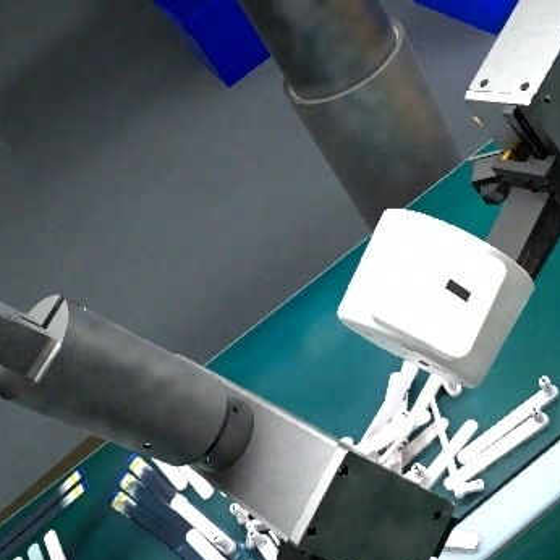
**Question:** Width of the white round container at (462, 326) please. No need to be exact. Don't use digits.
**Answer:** Eight centimetres

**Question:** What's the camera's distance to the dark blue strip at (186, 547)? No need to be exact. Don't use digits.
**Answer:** Seventy-five centimetres

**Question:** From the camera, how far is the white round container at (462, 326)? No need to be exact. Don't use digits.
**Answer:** Thirty-five centimetres

